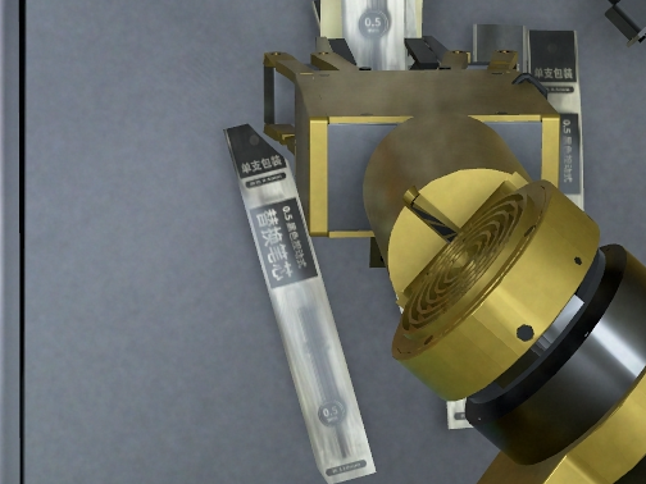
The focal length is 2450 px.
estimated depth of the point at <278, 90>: 944 mm
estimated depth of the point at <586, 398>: 627 mm
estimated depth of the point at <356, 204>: 796 mm
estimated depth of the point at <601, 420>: 627 mm
